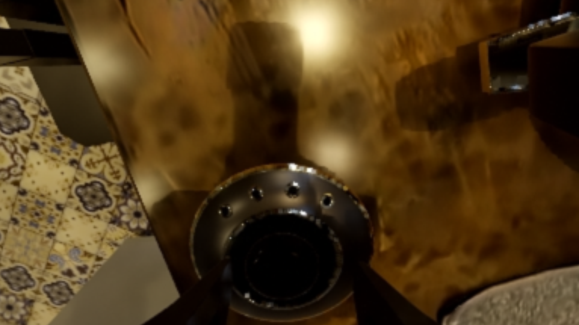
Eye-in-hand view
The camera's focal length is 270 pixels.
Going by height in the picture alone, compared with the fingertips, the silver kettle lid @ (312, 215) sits higher.
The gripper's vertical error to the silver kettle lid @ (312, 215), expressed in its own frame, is 0.8 inches up.
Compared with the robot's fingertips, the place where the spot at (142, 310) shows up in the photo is lower.
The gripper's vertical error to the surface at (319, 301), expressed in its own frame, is 0.9 inches down.
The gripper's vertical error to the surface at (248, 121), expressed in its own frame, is 2.1 inches up.
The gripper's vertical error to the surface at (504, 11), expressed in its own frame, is 3.8 inches up.
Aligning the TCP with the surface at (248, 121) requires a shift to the left.
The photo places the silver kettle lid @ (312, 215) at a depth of 4.0 inches.
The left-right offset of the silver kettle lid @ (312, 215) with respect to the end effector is 0.3 inches to the right.
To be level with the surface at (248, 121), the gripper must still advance 1.1 inches.
